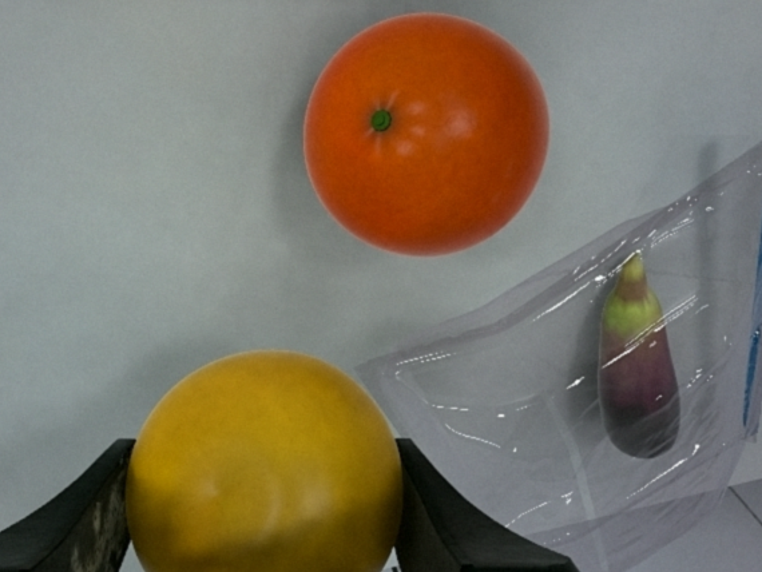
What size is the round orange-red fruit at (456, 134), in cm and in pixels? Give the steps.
True span ≈ 7.1 cm
Edges: (303, 134), (549, 134)
Span in the image = 549 - 303 = 246 px
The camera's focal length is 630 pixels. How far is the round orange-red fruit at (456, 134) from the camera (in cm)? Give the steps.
Distance = focal length × true span / span in the image = 630 × 7.1 / 246 = 18.2 cm
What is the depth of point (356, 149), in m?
0.177
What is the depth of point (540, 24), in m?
0.235
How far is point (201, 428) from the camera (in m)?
0.150
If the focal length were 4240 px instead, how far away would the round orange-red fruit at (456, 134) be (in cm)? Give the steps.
Distance = focal length × true span / span in the image = 4240 × 7.1 / 246 = 122.4 cm
